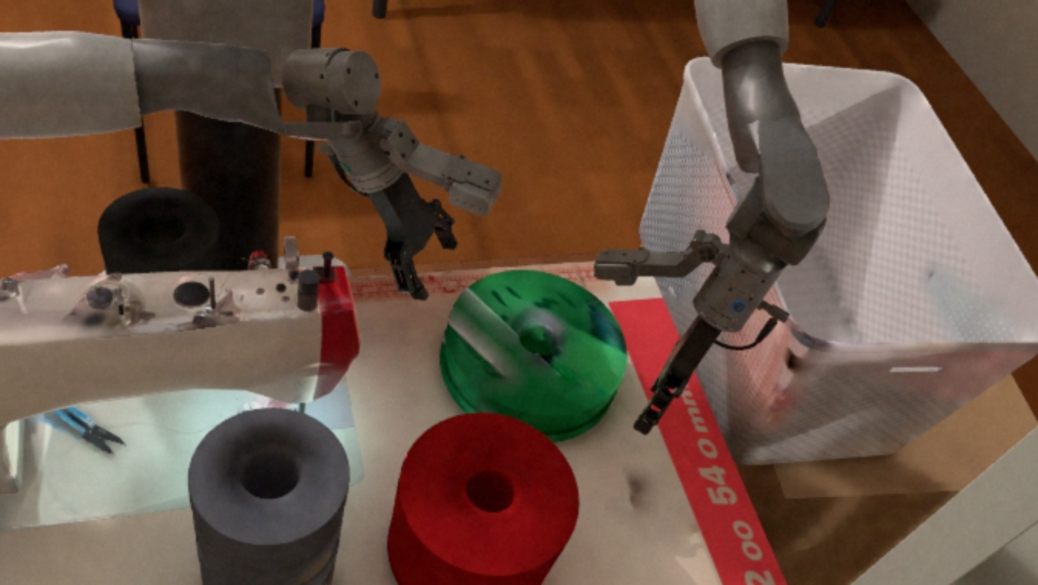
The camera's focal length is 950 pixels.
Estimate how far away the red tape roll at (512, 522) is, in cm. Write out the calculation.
Physical span ≈ 16.4 cm
Opposite edges: (401, 471), (553, 565)
Span in the image = sqrt((553 - 401)^2 + (565 - 471)^2) = 179 px
Depth = focal length * physical span / span in the image = 950 * 16.4 / 179 = 87.0 cm
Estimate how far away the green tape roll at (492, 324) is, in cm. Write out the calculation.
Physical span ≈ 21.1 cm
Opposite edges: (447, 322), (621, 381)
Span in the image = sqrt((621 - 447)^2 + (381 - 322)^2) = 184 px
Depth = focal length * physical span / span in the image = 950 * 21.1 / 184 = 108.9 cm
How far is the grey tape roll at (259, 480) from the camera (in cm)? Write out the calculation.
Physical span ≈ 11.8 cm
Opposite edges: (193, 521), (342, 521)
Span in the image = 342 - 193 = 149 px
Depth = focal length * physical span / span in the image = 950 * 11.8 / 149 = 75.2 cm
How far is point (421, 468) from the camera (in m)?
0.889
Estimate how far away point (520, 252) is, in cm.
236.0
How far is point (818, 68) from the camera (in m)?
1.311
